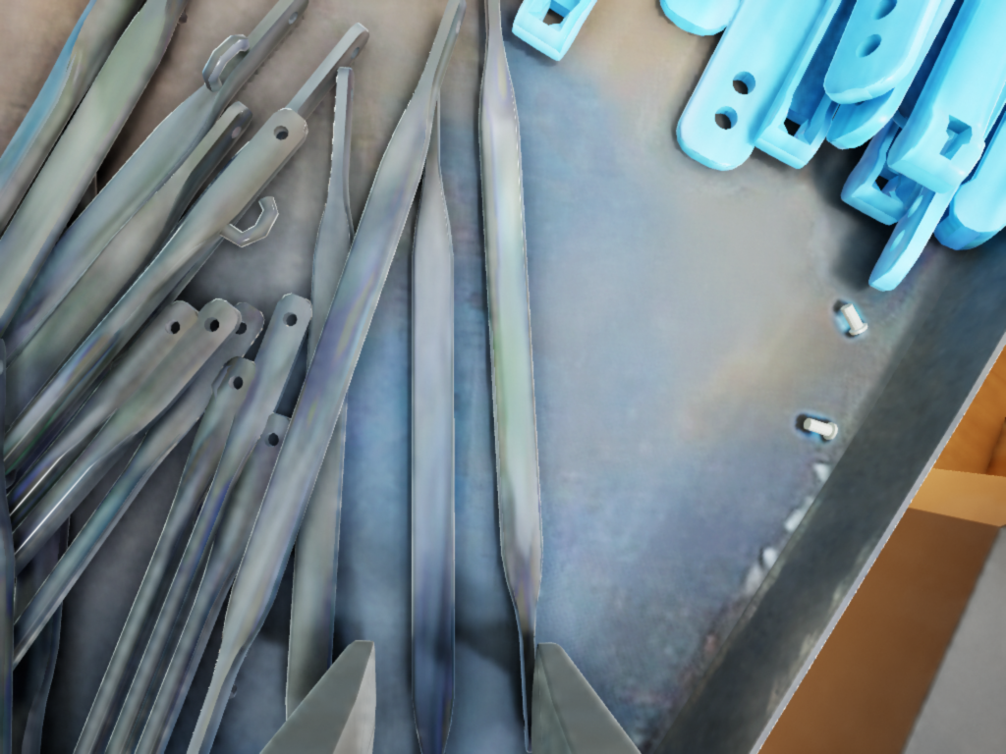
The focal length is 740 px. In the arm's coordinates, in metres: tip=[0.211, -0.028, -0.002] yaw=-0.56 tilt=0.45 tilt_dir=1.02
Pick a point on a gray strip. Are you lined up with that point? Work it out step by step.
Gray strip: at (157, 23)
Spot straight below the gripper: (455, 662)
Error right in the picture ≈ -0.045 m
Error up in the picture ≈ 0.091 m
Picture right, in the arm's axes = (cos(yaw), sin(yaw)) = (cos(-0.56), sin(-0.56)) = (0.847, -0.531)
Picture up, in the arm's axes = (-sin(yaw), cos(yaw)) = (0.531, 0.847)
Move = error right × picture right + error up × picture up = -0.045 × (0.847, -0.531) + 0.091 × (0.531, 0.847) = (0.010, 0.101) m
New position = tip + move = (0.211, -0.028) + (0.010, 0.101) = (0.221, 0.073) m
Distance to move = √(0.010² + 0.101²) = 0.101 m
Lined up (within 0.02 m)? 0.101 ≥ 0.02, so no
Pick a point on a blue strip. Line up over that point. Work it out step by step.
Blue strip: at (766, 62)
Spot straight below the gripper: (455, 662)
Error right in the picture ≈ 0.044 m
Error up in the picture ≈ 0.091 m
Picture right, in the arm's axes = (cos(yaw), sin(yaw)) = (cos(-0.56), sin(-0.56)) = (0.847, -0.531)
Picture up, in the arm's axes = (-sin(yaw), cos(yaw)) = (0.531, 0.847)
Move = error right × picture right + error up × picture up = 0.044 × (0.847, -0.531) + 0.091 × (0.531, 0.847) = (0.086, 0.054) m
New position = tip + move = (0.211, -0.028) + (0.086, 0.054) = (0.297, 0.026) m
Distance to move = √(0.086² + 0.054²) = 0.102 m
Lined up to begin with (within 0.02 m)? 0.102 ≥ 0.02, so no
